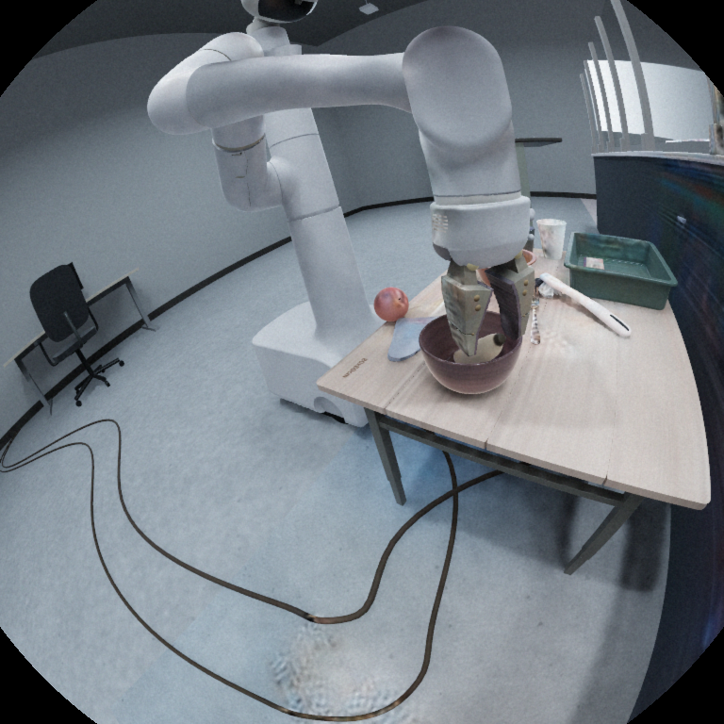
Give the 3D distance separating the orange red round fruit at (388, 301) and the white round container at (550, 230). 52.5 cm
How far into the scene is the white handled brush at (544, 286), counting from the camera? 56.8 cm
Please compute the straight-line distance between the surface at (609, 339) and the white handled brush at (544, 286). 20.4 cm
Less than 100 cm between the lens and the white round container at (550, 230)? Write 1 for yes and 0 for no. 1
